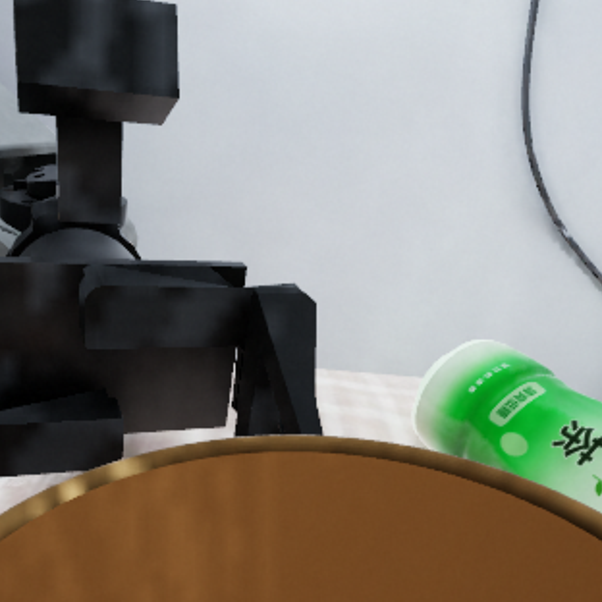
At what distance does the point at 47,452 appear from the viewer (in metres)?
0.19

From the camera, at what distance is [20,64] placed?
16.2 centimetres

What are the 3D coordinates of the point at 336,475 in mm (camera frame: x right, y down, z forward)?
(5, 24, 84)

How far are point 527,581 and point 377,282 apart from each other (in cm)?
43.0

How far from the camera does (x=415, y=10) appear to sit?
17.90 inches

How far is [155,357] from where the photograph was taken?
0.706 feet

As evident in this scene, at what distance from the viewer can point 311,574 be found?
0.09m

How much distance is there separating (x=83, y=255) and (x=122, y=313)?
44 millimetres

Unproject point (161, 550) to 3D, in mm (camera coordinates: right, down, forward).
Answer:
(-19, 35, 79)

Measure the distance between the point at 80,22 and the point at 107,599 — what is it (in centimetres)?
14.9

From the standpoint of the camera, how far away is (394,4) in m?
0.45

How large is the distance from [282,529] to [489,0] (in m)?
0.44

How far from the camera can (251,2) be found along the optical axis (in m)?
0.45

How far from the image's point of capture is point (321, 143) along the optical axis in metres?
0.47

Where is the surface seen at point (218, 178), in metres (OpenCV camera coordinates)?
(-0.064, -0.086, 0.479)

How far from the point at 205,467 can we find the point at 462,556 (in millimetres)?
35

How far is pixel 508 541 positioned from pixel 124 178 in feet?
1.48

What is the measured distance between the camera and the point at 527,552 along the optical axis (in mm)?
72
